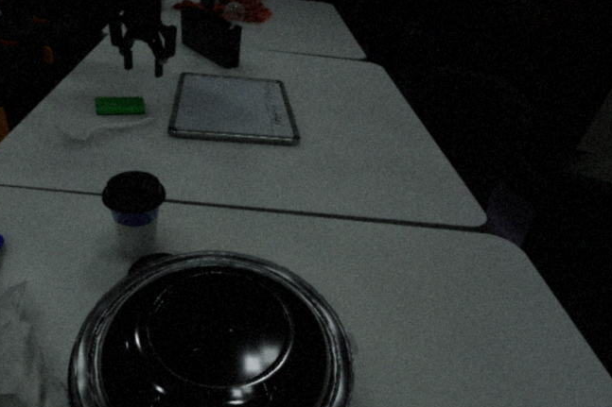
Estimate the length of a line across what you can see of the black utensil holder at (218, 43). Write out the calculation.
Physical span ~ 12.4 cm
Edges: (201, 54), (218, 16)
Span in the image = sqrt((218 - 201)**2 + (54 - 16)**2) = 42 px
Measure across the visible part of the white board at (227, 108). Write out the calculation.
Physical span ~ 28.2 cm
Edges: (173, 104), (293, 113)
Span in the image = sqrt((293 - 173)**2 + (113 - 104)**2) = 120 px
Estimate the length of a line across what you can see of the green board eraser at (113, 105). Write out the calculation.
Physical span ~ 10.2 cm
Edges: (95, 105), (144, 105)
Span in the image = 144 - 95 = 49 px
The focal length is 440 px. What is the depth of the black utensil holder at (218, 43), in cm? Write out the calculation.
Depth = focal length * physical span / span in the image = 440 * 12.4 / 42 = 129.9 cm
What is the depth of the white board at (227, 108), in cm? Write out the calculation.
Depth = focal length * physical span / span in the image = 440 * 28.2 / 120 = 103.4 cm
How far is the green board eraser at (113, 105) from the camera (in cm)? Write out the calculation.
Depth = focal length * physical span / span in the image = 440 * 10.2 / 49 = 91.6 cm
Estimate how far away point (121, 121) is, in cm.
95.6
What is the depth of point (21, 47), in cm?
111.9
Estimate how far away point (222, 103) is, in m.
1.069
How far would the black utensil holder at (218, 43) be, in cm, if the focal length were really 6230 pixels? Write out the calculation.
Depth = focal length * physical span / span in the image = 6230 * 12.4 / 42 = 1839.3 cm
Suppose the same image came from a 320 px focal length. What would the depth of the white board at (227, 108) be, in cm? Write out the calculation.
Depth = focal length * physical span / span in the image = 320 * 28.2 / 120 = 75.2 cm
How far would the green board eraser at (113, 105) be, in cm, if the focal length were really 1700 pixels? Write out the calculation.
Depth = focal length * physical span / span in the image = 1700 * 10.2 / 49 = 353.9 cm
